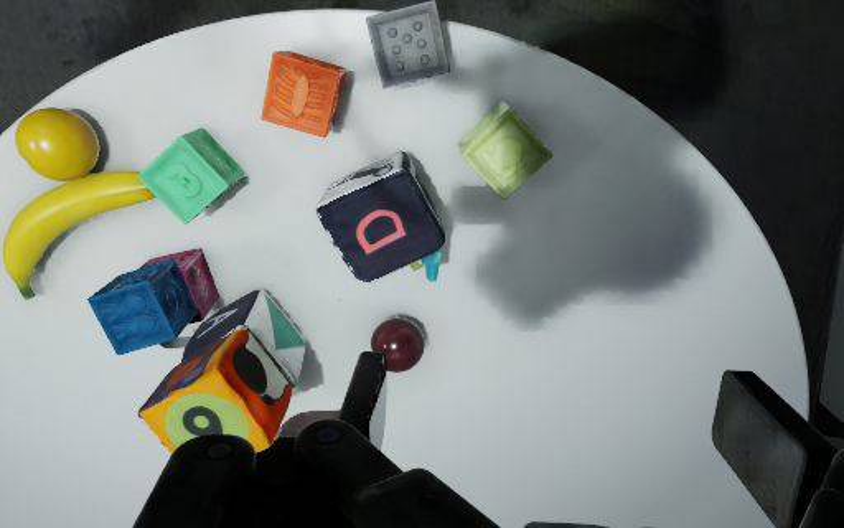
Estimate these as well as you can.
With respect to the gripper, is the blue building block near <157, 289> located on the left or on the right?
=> Left
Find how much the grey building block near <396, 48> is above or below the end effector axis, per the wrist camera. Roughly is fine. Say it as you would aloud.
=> Ten centimetres up
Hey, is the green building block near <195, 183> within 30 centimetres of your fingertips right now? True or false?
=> False
